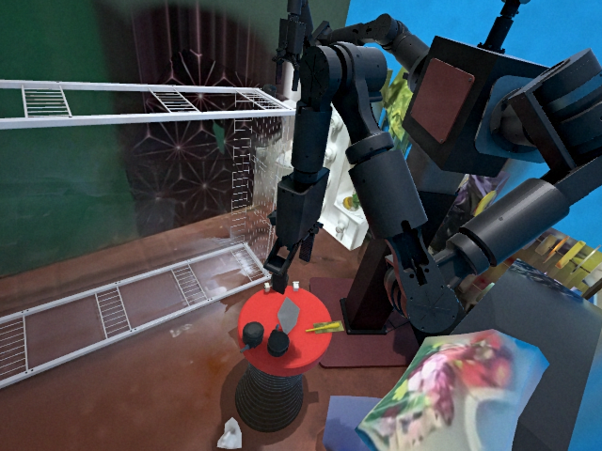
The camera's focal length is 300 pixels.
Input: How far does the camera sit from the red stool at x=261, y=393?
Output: about 924 millimetres
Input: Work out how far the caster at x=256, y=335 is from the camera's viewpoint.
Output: about 733 millimetres
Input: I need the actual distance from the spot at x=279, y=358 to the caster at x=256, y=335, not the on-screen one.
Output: about 83 millimetres
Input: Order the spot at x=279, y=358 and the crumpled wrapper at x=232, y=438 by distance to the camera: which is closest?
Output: the spot at x=279, y=358
